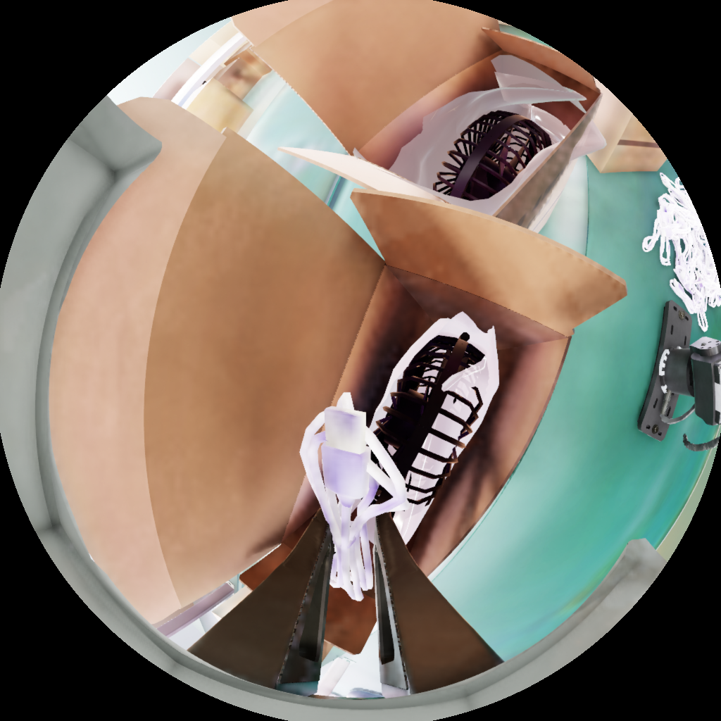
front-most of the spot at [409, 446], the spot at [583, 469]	the spot at [409, 446]
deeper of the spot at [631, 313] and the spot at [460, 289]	the spot at [631, 313]
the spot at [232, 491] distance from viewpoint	76mm
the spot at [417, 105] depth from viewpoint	100mm
